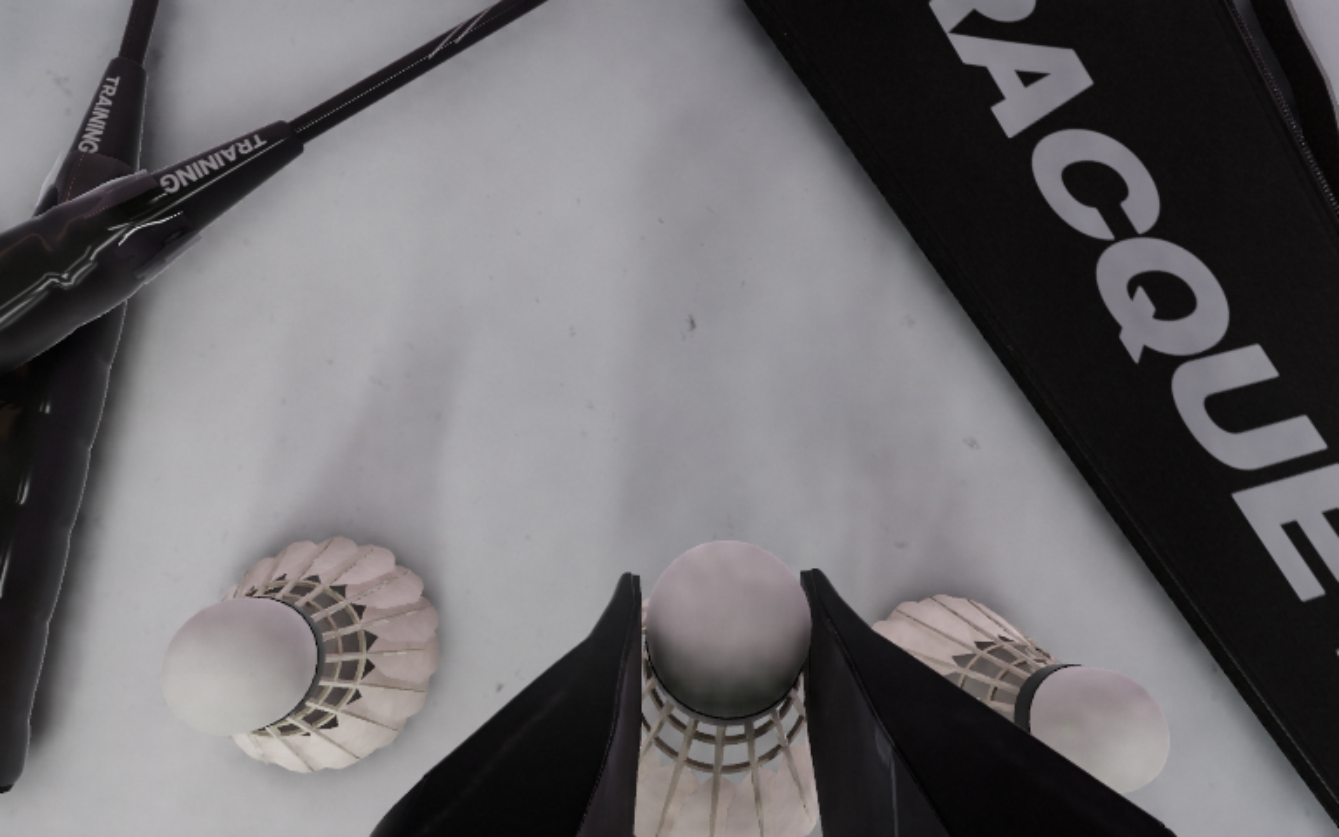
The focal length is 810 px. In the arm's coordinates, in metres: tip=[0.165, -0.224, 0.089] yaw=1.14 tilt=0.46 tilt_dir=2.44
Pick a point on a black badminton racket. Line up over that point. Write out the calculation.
Black badminton racket: at (110, 250)
Where the gripper would land: (657, 642)
Offset right in the picture: about -0.144 m
Offset up in the picture: about 0.096 m
Picture right, in the arm's axes = (cos(yaw), sin(yaw)) = (cos(1.14), sin(1.14)) = (0.418, 0.909)
Picture up, in the arm's axes = (-sin(yaw), cos(yaw)) = (-0.909, 0.418)
Move = offset right * picture right + offset up * picture up = -0.144 * (0.418, 0.909) + 0.096 * (-0.909, 0.418) = (-0.147, -0.091) m
New position = tip + move = (0.165, -0.224) + (-0.147, -0.091) = (0.018, -0.315) m
Distance to move = sqrt((-0.147)^2 + (-0.091)^2) = 0.173 m
Lined up to begin with (within 0.02 m)? 0.173 >= 0.02, so no
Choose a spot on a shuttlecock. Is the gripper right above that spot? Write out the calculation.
Shuttlecock: at (1081, 729)
Where the gripper would land: (657, 642)
Offset right in the picture: about 0.080 m
Offset up in the picture: about -0.017 m
Picture right, in the arm's axes = (cos(yaw), sin(yaw)) = (cos(1.14), sin(1.14)) = (0.418, 0.909)
Picture up, in the arm's axes = (-sin(yaw), cos(yaw)) = (-0.909, 0.418)
Move = offset right * picture right + offset up * picture up = 0.080 * (0.418, 0.909) + (-0.017) * (-0.909, 0.418) = (0.049, 0.066) m
New position = tip + move = (0.165, -0.224) + (0.049, 0.066) = (0.214, -0.158) m
Distance to move = sqrt(0.049^2 + 0.066^2) = 0.082 m
Lined up (within 0.02 m)? 0.082 >= 0.02, so no
